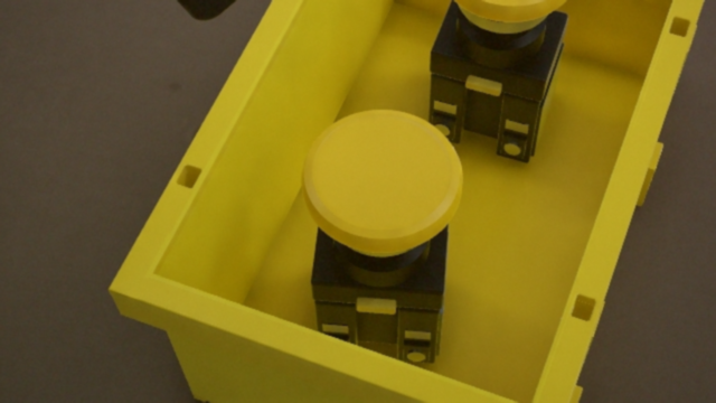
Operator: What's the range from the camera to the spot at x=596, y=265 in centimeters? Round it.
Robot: Its depth is about 31cm.
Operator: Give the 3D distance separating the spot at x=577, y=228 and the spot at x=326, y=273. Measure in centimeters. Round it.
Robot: I'd say 9cm.
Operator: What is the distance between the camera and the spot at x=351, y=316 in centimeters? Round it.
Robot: It's roughly 36cm from the lens.
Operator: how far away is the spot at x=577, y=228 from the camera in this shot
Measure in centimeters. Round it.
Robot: Around 40cm.
